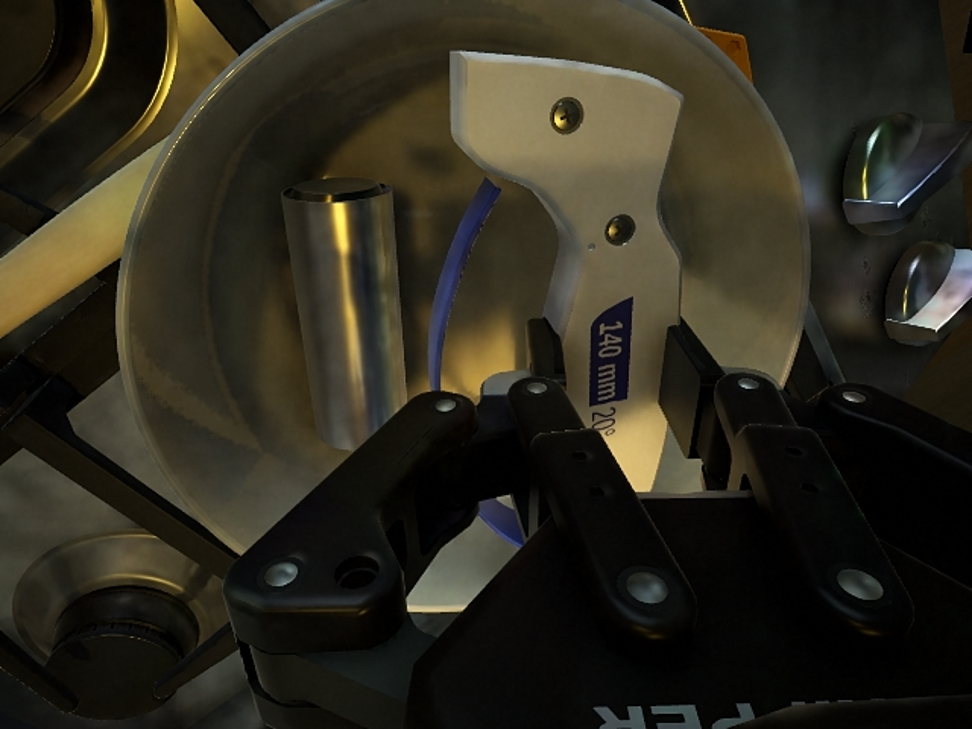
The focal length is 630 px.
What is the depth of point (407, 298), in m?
0.213
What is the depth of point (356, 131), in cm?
18.6
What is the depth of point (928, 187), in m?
0.252
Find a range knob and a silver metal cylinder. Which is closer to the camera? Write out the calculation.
Range knob: at (913, 283), depth ≈ 29.1 cm
Silver metal cylinder: at (343, 284), depth ≈ 17.5 cm
Comparison: 17.5 < 29.1
Closer: silver metal cylinder
